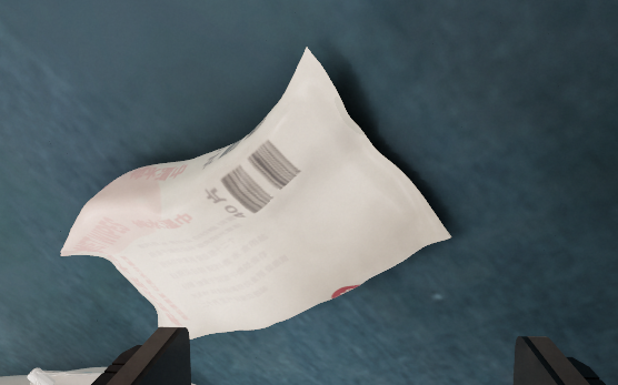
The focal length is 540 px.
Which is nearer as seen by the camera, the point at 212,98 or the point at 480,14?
the point at 480,14

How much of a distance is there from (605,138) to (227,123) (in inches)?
5.57

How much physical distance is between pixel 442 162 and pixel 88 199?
0.605 feet

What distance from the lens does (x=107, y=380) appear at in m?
0.12

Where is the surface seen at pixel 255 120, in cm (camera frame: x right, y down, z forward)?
(-2.2, -3.0, 22.0)

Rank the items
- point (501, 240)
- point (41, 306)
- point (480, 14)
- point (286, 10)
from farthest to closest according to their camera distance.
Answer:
point (41, 306) > point (501, 240) > point (286, 10) > point (480, 14)

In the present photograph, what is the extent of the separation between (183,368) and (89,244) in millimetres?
130

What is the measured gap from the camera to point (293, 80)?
6.90 inches

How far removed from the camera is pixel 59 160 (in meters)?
0.27

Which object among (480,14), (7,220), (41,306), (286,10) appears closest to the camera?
(480,14)

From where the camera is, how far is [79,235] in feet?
0.79

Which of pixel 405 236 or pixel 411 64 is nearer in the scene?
pixel 411 64

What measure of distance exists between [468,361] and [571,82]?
14.1 centimetres

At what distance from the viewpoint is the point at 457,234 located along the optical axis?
21.6cm

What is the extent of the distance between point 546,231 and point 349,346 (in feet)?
0.39

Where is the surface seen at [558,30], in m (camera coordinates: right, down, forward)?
(0.077, -0.050, 0.164)

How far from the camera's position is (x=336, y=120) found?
7.14 inches

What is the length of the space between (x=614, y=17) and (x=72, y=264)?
296 mm

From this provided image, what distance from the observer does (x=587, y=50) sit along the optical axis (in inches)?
6.47

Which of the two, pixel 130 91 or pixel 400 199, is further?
pixel 130 91

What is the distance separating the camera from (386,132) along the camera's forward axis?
203 mm

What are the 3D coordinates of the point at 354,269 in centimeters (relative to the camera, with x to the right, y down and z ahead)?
(1.8, 3.1, 21.6)

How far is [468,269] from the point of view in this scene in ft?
0.73
